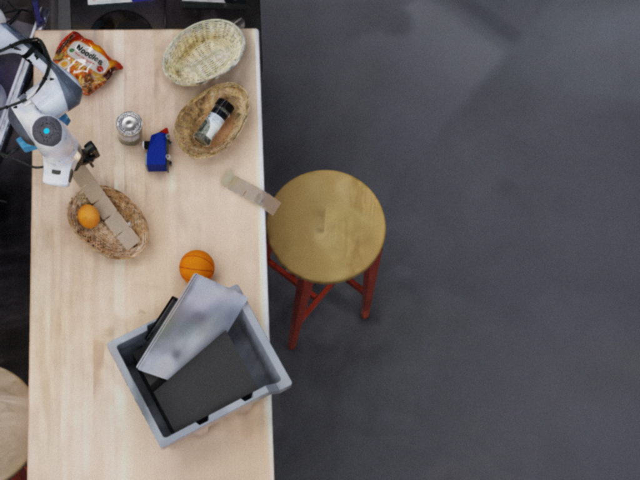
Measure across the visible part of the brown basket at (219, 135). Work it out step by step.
Physical size ≈ 23.4 cm
Edge pixels: (182, 150), (244, 88)
Size in the image = sqrt((244 - 182)^2 + (150 - 88)^2) = 88 px
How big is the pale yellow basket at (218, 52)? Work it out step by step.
Physical size ≈ 23.6 cm
Edge pixels: (163, 71), (242, 32)
Size in the image = sqrt((242 - 163)^2 + (71 - 32)^2) = 88 px
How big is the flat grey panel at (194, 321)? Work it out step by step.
Physical size ≈ 26.6 cm
Edge pixels: (158, 377), (219, 283)
Size in the image = sqrt((219 - 158)^2 + (377 - 283)^2) = 112 px
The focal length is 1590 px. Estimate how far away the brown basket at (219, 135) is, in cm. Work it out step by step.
Distance = focal length * physical size / size in the image = 1590 * 23.4 / 88 = 422.8 cm
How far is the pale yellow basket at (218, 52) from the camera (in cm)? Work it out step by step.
Distance = focal length * physical size / size in the image = 1590 * 23.6 / 88 = 426.4 cm
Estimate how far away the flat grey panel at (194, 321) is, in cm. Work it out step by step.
Distance = focal length * physical size / size in the image = 1590 * 26.6 / 112 = 377.6 cm
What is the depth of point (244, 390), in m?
3.81
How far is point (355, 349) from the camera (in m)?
5.02
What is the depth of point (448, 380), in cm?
500.7
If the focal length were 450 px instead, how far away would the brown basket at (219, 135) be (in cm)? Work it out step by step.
Distance = focal length * physical size / size in the image = 450 * 23.4 / 88 = 119.7 cm
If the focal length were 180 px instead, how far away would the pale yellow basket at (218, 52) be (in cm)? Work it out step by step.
Distance = focal length * physical size / size in the image = 180 * 23.6 / 88 = 48.3 cm
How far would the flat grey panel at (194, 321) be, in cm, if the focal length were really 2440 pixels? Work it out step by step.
Distance = focal length * physical size / size in the image = 2440 * 26.6 / 112 = 579.5 cm
